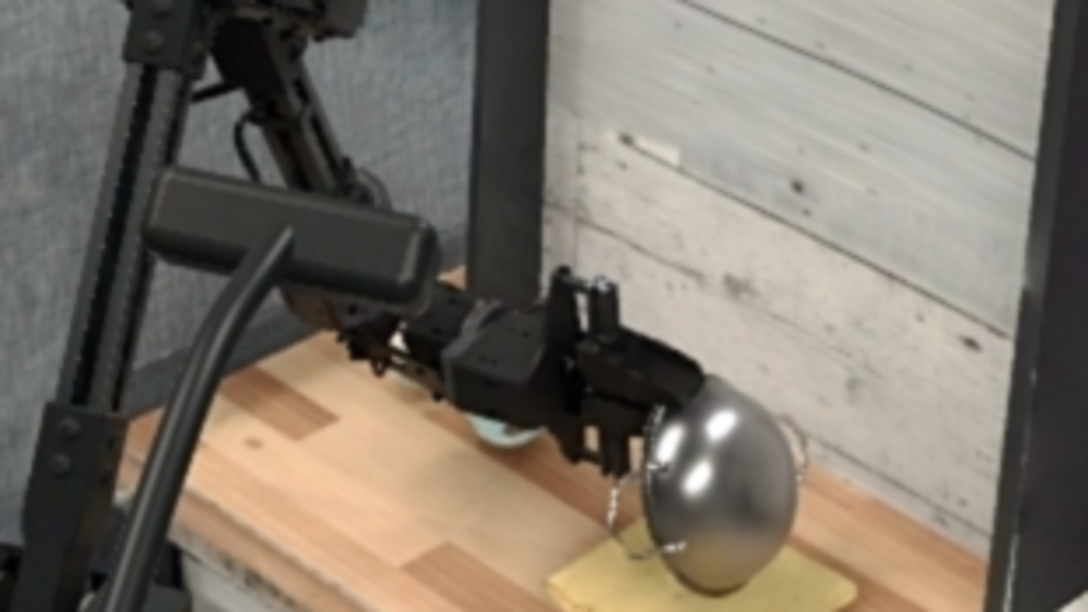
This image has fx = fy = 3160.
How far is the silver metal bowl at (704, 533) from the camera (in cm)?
139.0
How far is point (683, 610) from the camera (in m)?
1.392
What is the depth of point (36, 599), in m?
1.153
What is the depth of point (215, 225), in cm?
94.2
